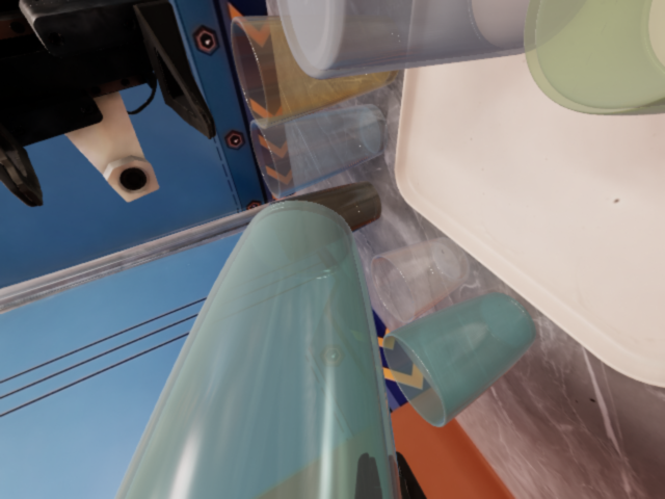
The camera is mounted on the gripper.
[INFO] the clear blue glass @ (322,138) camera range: 30.6 centimeters
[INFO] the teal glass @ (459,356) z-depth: 22.5 centimeters
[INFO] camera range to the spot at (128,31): 18.6 centimeters
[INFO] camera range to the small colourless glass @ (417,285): 27.1 centimeters
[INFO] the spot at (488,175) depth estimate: 24.2 centimeters
